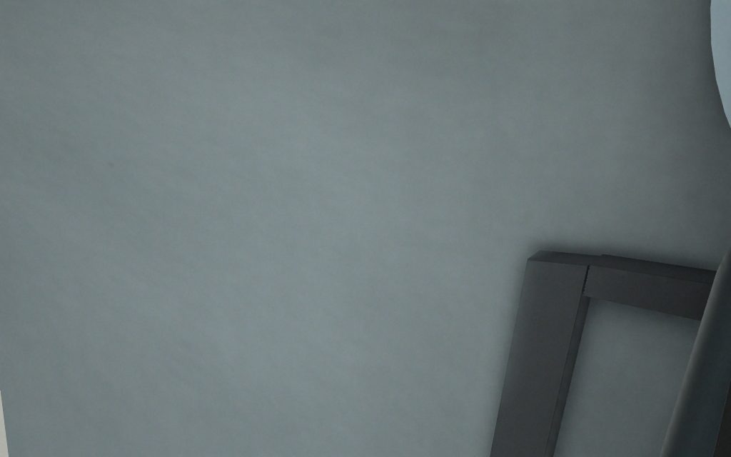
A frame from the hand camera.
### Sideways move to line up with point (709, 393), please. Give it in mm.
right: 50 millimeters

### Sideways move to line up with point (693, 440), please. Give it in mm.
right: 50 millimeters

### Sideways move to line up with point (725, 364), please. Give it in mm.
right: 51 millimeters

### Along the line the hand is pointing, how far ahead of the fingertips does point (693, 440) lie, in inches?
1.1 inches

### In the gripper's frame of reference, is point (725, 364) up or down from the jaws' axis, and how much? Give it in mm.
down: 14 millimeters

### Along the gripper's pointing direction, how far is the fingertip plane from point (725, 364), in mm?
28 millimeters

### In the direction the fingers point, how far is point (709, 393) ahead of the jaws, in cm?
2.8 centimeters

